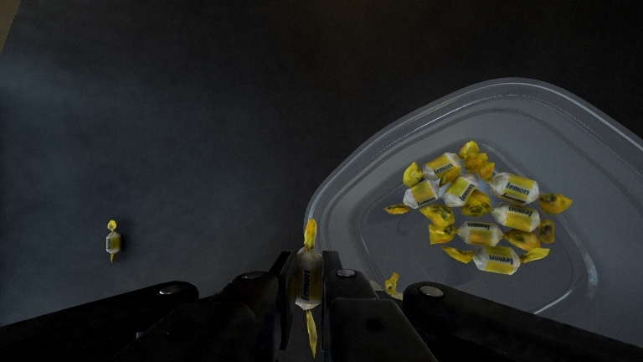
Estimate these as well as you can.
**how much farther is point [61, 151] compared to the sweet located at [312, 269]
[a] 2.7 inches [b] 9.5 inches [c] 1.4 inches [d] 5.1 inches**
b

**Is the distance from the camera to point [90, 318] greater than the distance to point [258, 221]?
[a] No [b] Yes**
a

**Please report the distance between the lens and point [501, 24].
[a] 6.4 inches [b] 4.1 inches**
a

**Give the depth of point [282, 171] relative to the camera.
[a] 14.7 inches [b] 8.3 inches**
b

